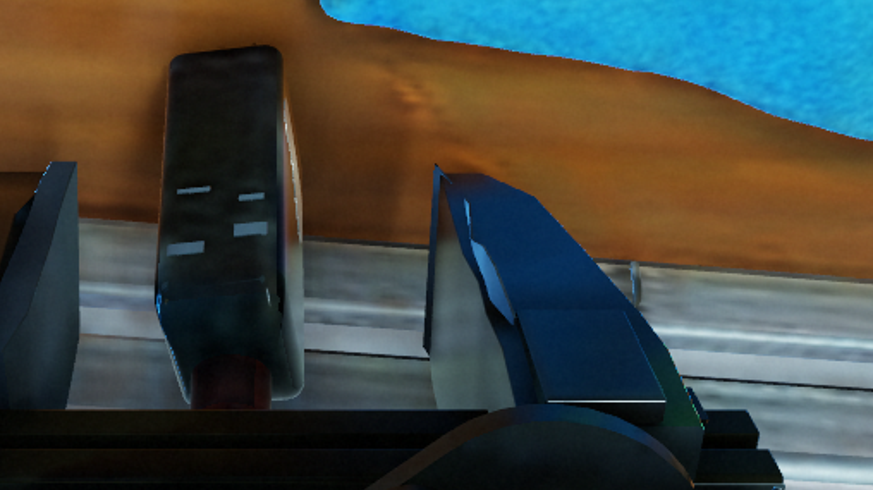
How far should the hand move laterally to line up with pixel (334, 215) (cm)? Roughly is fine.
right 1 cm
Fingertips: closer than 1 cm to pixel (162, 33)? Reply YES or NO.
NO
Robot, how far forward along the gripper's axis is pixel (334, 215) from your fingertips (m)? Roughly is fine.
0.03 m
